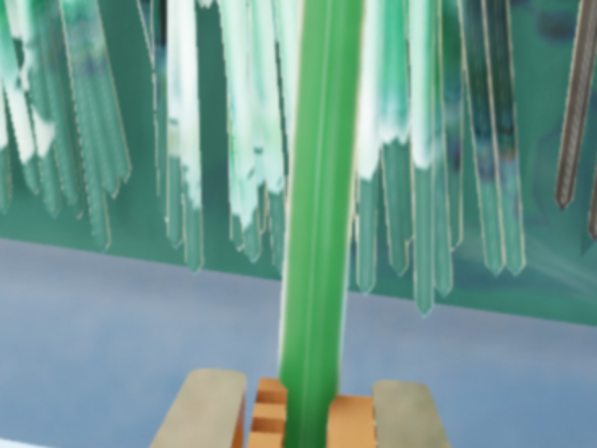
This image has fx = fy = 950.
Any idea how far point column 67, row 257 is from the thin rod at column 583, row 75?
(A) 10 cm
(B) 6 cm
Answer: (A)
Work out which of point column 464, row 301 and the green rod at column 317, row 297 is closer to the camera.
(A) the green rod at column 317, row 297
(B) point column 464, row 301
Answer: (A)
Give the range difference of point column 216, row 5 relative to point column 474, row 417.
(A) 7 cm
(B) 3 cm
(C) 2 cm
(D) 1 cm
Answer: (B)
